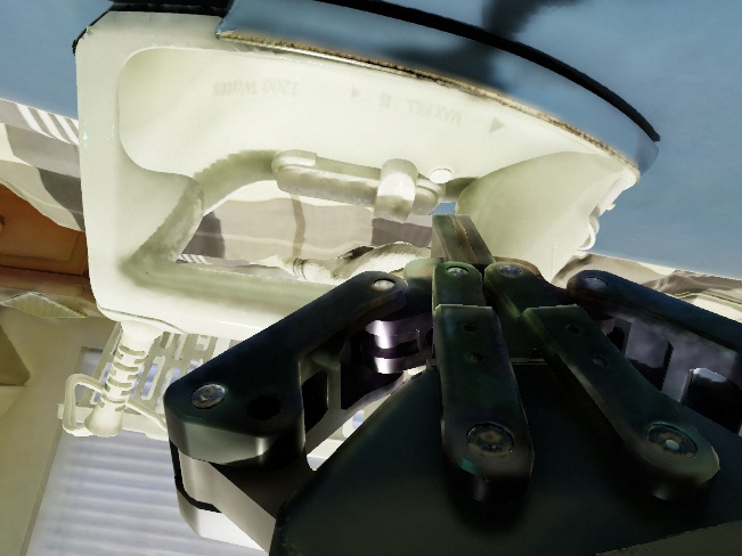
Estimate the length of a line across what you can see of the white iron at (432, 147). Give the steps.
Real size ≈ 22.5 cm
Opposite edges: (81, 181), (640, 128)
Size in pixels = √((640 - 81)² + (181 - 128)²) = 562 px
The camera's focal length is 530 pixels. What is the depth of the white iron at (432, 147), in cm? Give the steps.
Distance = focal length · real size / size in pixels = 530 · 22.5 / 562 = 21.2 cm
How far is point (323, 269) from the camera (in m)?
0.58
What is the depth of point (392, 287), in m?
0.12
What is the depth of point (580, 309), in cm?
10.4
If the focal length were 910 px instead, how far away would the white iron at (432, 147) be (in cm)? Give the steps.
Distance = focal length · real size / size in pixels = 910 · 22.5 / 562 = 36.4 cm
